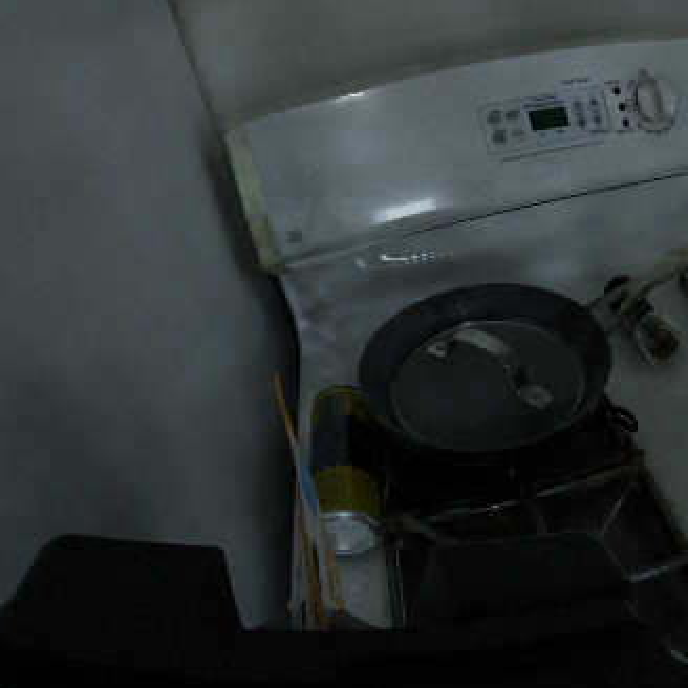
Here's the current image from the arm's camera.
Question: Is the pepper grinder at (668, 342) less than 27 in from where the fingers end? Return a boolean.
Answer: True

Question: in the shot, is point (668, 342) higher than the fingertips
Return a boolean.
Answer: True

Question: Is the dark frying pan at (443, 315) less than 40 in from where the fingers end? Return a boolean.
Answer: True

